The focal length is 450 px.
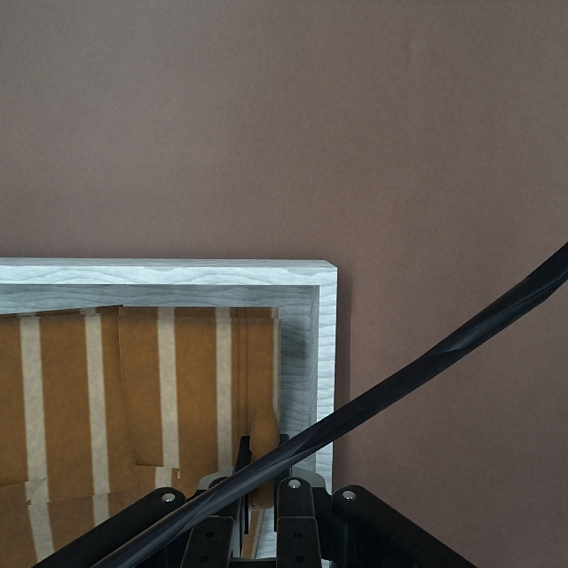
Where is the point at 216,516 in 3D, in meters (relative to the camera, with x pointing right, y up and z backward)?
(-0.020, -0.069, -0.133)

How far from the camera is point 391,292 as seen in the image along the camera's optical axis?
0.818ft

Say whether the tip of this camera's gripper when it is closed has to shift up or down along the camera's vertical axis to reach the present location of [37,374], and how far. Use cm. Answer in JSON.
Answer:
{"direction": "up", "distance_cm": 3.7}

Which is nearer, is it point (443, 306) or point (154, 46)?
point (154, 46)

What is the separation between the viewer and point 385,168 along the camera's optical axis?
0.787ft

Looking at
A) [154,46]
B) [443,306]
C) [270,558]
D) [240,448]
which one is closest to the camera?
[270,558]

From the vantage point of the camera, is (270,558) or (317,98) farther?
(317,98)

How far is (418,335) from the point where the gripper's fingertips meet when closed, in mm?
110

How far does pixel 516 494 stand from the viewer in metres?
0.27

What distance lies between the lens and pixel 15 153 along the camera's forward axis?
0.23 metres

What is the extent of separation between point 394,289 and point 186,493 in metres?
0.15

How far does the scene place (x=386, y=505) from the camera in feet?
0.47

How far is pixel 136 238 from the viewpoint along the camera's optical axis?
0.24 m

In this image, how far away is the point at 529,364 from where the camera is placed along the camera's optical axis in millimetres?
258

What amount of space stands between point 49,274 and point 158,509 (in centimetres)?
11.3

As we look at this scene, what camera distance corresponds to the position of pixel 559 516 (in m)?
0.27

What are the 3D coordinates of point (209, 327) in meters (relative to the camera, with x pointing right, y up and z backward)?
(-0.033, -0.020, -0.199)

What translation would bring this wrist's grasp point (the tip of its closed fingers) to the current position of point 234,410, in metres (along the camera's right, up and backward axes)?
(-0.014, 0.020, 0.001)

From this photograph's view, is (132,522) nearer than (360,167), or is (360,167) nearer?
(132,522)

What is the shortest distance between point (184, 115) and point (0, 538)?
219 millimetres

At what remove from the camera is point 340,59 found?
232mm

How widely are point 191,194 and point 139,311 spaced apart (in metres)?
0.07

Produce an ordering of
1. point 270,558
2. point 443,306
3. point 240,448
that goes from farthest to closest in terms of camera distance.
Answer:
point 443,306
point 240,448
point 270,558

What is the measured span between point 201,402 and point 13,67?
0.632 feet

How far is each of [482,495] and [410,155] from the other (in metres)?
0.20

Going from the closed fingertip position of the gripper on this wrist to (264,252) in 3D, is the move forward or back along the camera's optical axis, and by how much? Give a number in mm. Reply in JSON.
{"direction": "forward", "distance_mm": 43}

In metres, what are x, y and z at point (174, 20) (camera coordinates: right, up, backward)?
(-0.055, 0.133, -0.226)
